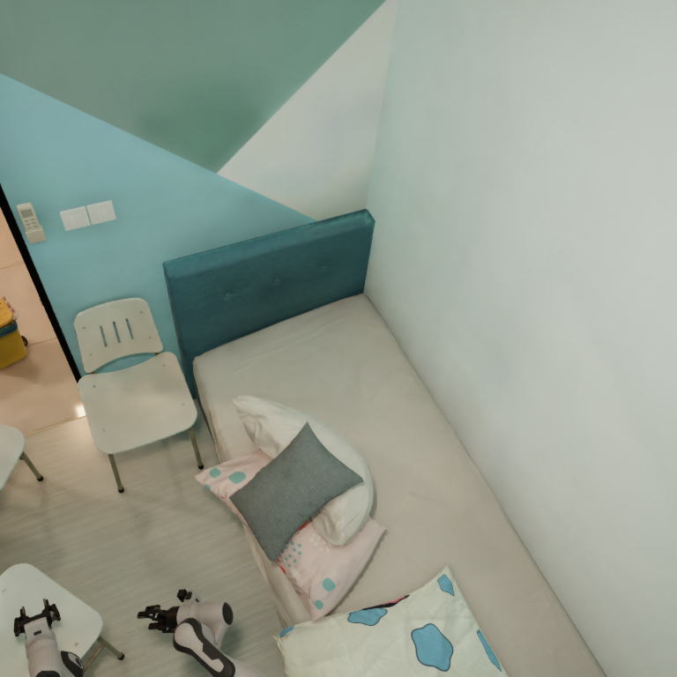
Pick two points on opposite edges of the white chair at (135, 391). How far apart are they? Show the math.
Physical size ≈ 42.8 cm
Edge pixels: (83, 406), (184, 377)
Size in pixels = √((184 − 83)² + (406 − 377)²) = 105 px
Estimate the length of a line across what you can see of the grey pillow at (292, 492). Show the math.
Physical size ≈ 39.7 cm
Edge pixels: (252, 532), (332, 454)
Size in pixels = √((332 − 252)² + (532 − 454)²) = 112 px
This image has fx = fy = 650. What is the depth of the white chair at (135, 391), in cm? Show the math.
Depth = focal length × physical size / size in pixels = 650 × 42.8 / 105 = 265.0 cm
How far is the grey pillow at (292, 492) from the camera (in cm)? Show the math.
Depth = focal length × physical size / size in pixels = 650 × 39.7 / 112 = 230.4 cm
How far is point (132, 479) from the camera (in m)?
3.027
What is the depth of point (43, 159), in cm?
206.4
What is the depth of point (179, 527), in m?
2.911
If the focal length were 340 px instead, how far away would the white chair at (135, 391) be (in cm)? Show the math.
Depth = focal length × physical size / size in pixels = 340 × 42.8 / 105 = 138.6 cm
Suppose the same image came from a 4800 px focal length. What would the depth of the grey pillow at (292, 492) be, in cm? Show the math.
Depth = focal length × physical size / size in pixels = 4800 × 39.7 / 112 = 1701.4 cm
